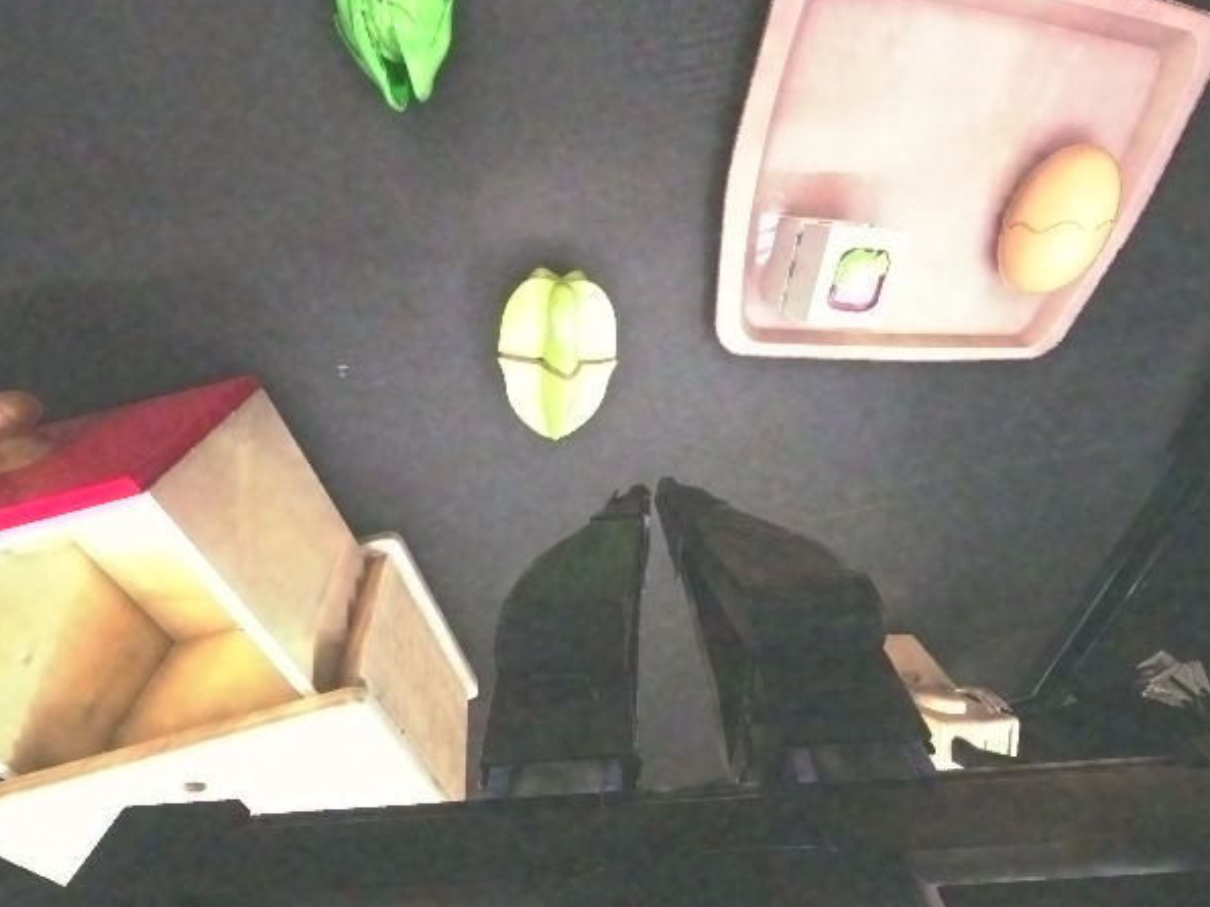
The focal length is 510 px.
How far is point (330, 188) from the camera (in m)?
0.19
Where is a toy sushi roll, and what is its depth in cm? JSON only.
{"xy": [867, 265], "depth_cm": 20.5}
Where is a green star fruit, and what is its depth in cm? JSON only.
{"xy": [580, 316], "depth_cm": 20.4}
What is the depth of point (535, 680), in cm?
7.5
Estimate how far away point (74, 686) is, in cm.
21.5
